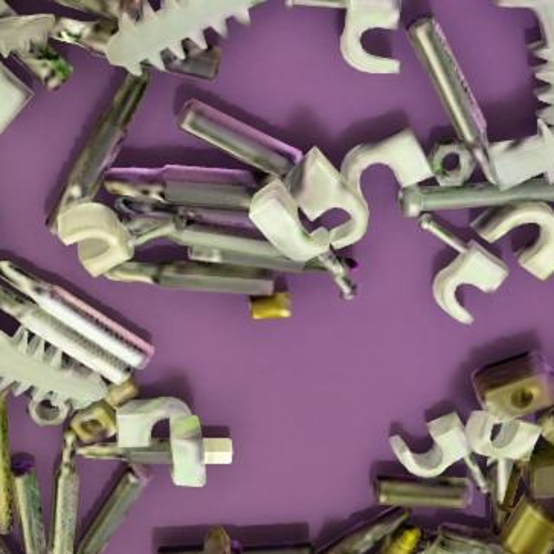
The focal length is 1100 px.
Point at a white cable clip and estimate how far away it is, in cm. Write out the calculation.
Pixel: (188, 440)
Endpoints: (187, 415), (187, 484)
Size in the image = 484 - 415 = 69 px
Real size: about 1.2 cm
Depth = focal length * real size / size in the image = 1100 * 1.2 / 69 = 19.1 cm
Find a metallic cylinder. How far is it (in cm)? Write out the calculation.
Pixel: (396, 484)
Endpoints: (372, 489), (472, 493)
Size in the image = sqrt((472 - 372)^2 + (493 - 489)^2) = 100 px
Real size: about 1.8 cm
Depth = focal length * real size / size in the image = 1100 * 1.8 / 100 = 19.8 cm
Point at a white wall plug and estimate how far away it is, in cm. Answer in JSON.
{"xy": [185, 12], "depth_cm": 15.7}
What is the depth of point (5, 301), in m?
0.180
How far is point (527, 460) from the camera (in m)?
0.193
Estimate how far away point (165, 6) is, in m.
0.157
